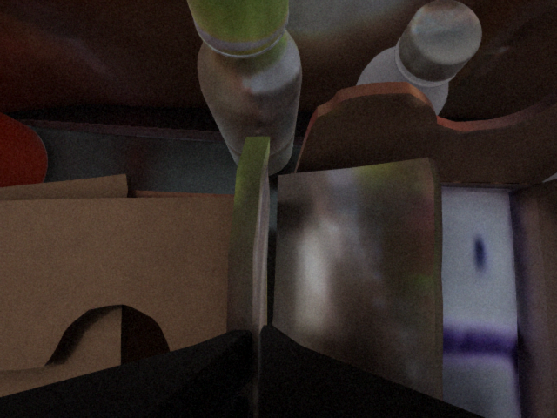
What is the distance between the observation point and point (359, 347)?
0.102m

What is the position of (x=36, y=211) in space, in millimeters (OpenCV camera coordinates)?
(-88, 1, 116)

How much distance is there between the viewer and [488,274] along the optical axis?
0.476ft

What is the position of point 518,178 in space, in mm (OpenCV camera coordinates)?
(100, -13, 134)

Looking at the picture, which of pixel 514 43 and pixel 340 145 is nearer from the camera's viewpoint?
pixel 340 145

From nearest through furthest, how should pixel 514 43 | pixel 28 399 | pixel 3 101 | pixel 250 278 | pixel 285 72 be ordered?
pixel 28 399
pixel 250 278
pixel 285 72
pixel 514 43
pixel 3 101

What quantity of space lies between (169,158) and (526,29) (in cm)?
25.9

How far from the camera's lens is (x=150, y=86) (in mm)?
251

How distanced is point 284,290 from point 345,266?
1.20 inches

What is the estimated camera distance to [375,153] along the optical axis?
117 mm

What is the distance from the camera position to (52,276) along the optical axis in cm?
11.4

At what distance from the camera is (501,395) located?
13.9 cm

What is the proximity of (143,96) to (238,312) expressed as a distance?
248 millimetres

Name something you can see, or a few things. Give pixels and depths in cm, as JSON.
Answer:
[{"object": "green capped bottle", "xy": [246, 82], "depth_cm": 13.7}]

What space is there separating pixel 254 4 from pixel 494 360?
0.170 meters

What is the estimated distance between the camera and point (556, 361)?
12.4 cm

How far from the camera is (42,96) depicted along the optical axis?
265 millimetres
